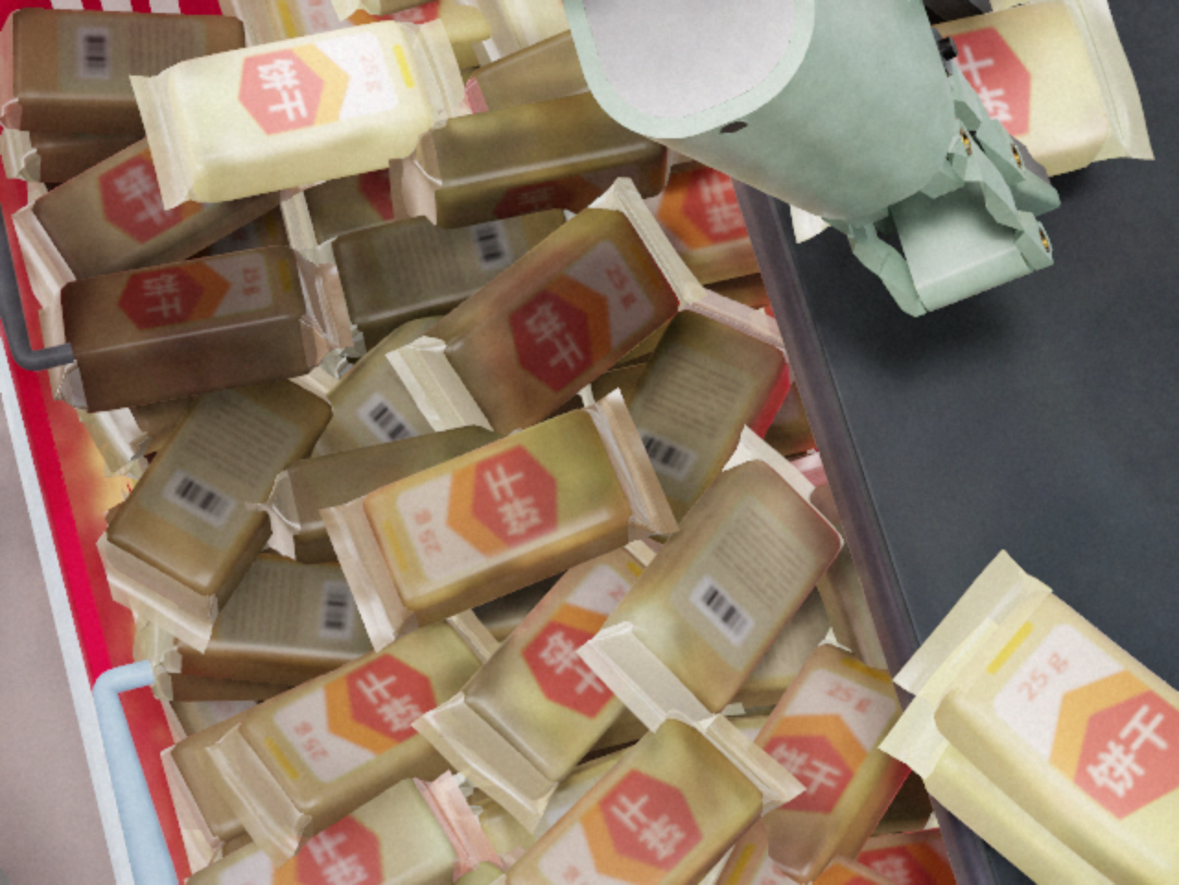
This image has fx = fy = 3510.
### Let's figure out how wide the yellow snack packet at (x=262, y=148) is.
41 mm

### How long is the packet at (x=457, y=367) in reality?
86 mm

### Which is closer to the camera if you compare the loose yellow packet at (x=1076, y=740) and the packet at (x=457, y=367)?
the loose yellow packet

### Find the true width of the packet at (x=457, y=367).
39 mm

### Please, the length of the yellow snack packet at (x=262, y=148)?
91 mm

